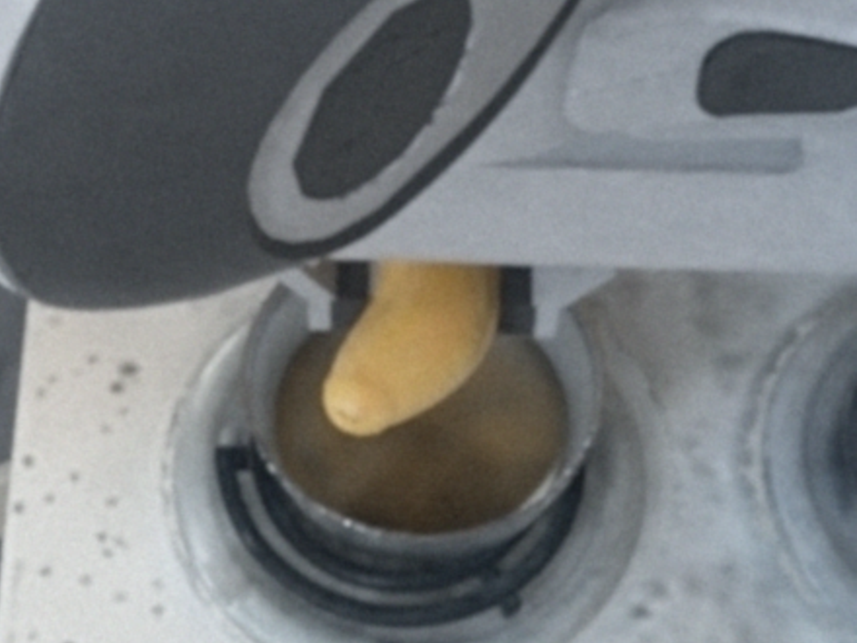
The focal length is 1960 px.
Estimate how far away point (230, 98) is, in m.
0.223
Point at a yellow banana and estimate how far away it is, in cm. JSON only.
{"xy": [374, 369], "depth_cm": 44.2}
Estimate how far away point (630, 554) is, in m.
0.529
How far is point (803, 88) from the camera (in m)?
0.349
